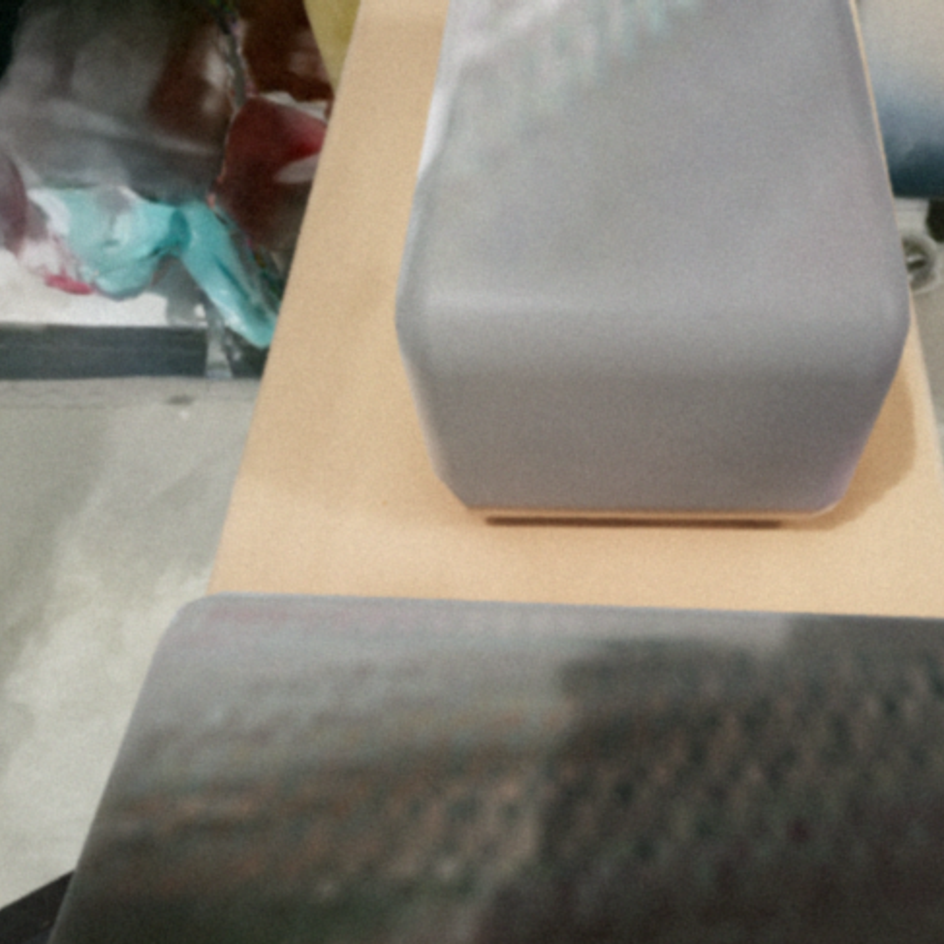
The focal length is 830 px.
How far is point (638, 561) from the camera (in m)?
0.147
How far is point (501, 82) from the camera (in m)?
0.127
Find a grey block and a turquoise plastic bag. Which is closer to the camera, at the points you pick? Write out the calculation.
Grey block: pixel (652, 311), depth ≈ 10.7 cm
Turquoise plastic bag: pixel (208, 249), depth ≈ 86.2 cm
Depths: 10.7 < 86.2
Closer to the camera: grey block
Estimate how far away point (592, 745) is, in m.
0.067
